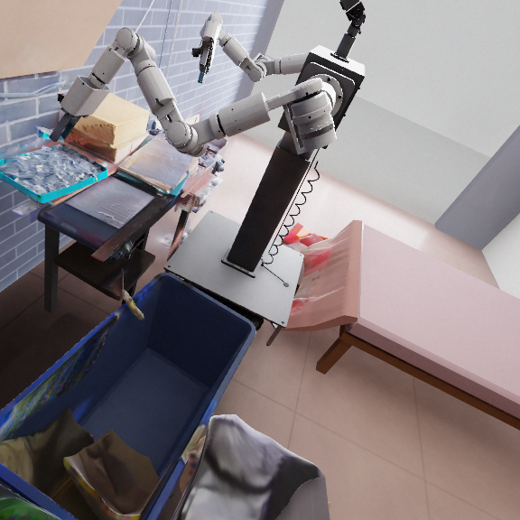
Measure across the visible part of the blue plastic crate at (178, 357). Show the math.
Physical span ≈ 40.5 cm
Opposite edges: (56, 362), (197, 442)
Span in pixels = √((197 - 56)² + (442 - 362)²) = 162 px
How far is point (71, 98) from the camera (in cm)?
89.0
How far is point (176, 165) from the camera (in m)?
1.429
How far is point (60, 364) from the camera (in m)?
0.895
